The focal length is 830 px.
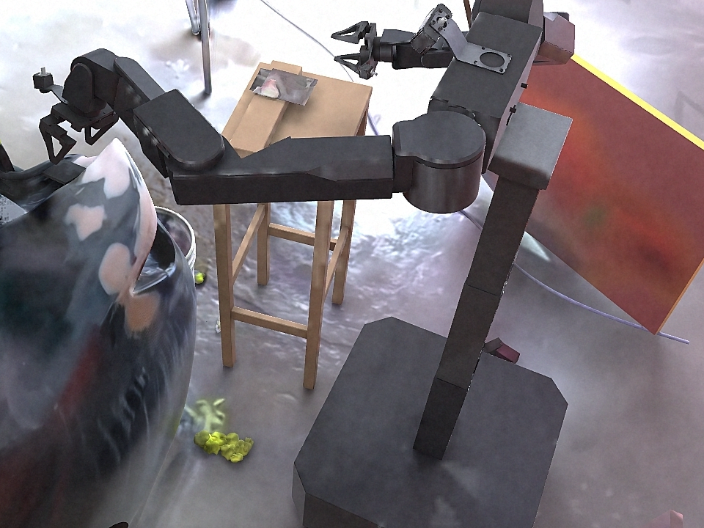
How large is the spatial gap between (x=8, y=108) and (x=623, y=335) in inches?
96.44

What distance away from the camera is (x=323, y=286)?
2133mm

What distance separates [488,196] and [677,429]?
105.8cm

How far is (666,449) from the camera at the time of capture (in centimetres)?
250.6

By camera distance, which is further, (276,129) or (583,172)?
(583,172)

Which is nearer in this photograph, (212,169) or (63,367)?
(212,169)

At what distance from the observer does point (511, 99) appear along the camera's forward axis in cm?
130.1

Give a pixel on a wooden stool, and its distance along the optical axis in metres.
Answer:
[262,215], 2.464 metres

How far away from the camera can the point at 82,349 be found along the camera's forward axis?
1.39 m

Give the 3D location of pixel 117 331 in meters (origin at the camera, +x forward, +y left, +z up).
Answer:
(1.480, 0.425, -0.122)

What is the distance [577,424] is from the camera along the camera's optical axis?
2533 millimetres

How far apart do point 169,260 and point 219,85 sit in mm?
1866

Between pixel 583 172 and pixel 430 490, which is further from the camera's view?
pixel 583 172

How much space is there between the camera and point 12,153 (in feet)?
10.03

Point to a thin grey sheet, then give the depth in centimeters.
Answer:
(295, 87), 200.6 centimeters

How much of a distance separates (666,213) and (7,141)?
2345mm

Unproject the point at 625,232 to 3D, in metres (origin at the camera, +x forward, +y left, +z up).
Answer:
(2.646, -0.861, 0.098)

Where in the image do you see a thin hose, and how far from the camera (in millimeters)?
(581, 305), 2816 millimeters

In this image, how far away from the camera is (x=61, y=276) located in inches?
54.17

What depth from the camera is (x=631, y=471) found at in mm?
2449
